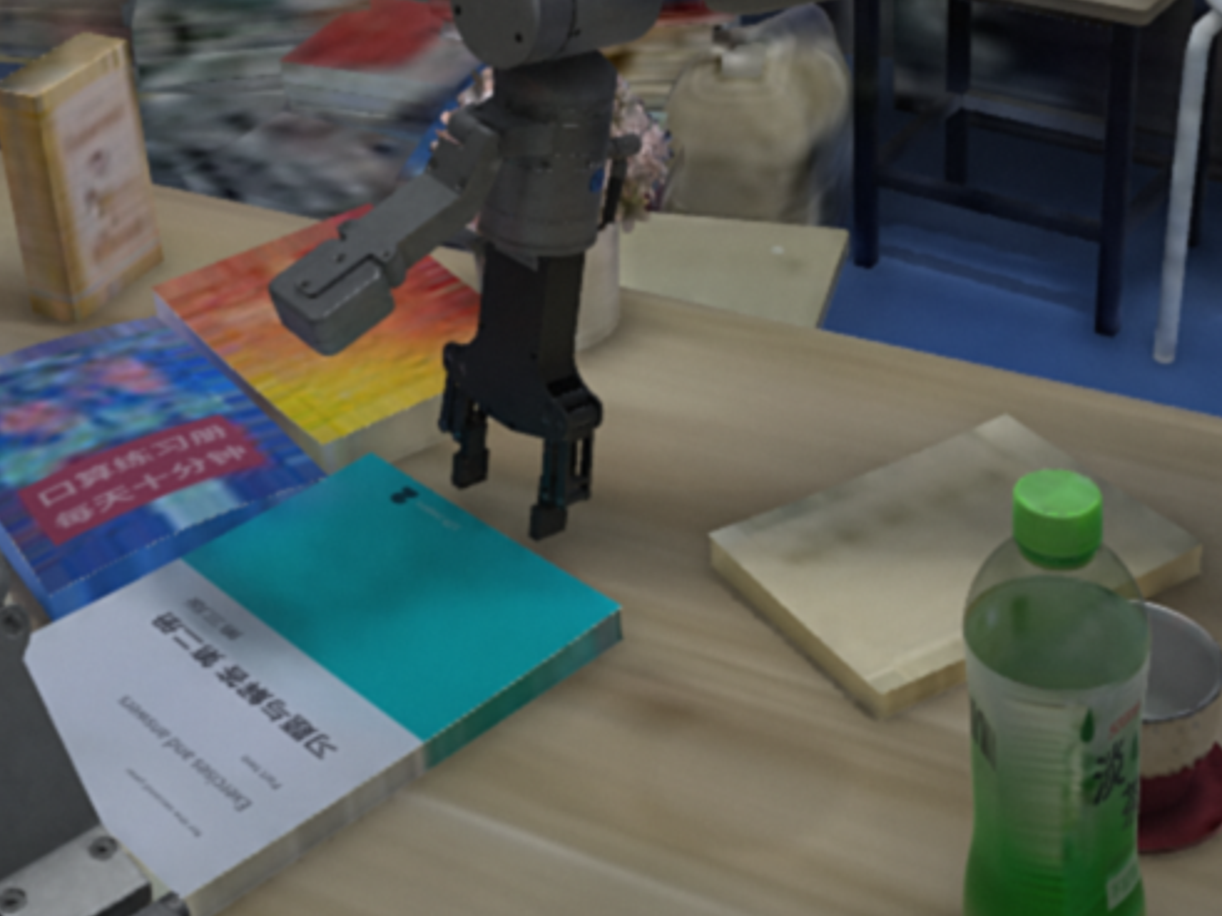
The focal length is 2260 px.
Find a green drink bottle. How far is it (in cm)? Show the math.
Location: (1036, 643)
Edges: (971, 773), (1139, 775)
Size in the image = √((1139 − 971)² + (775 − 773)²) = 168 px
Real size ≈ 5.9 cm
Distance from the camera = focal length × real size ÷ size in the image = 2260 × 5.9 ÷ 168 = 79.4 cm
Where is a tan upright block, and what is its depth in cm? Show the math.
Location: (65, 185)
Edges: (55, 47), (99, 308)
Size in the image = √((99 − 55)² + (308 − 47)²) = 265 px
Real size ≈ 16.3 cm
Distance from the camera = focal length × real size ÷ size in the image = 2260 × 16.3 ÷ 265 = 139.0 cm
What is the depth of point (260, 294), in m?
1.338
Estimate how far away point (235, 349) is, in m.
1.288
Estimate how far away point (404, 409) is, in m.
1.201
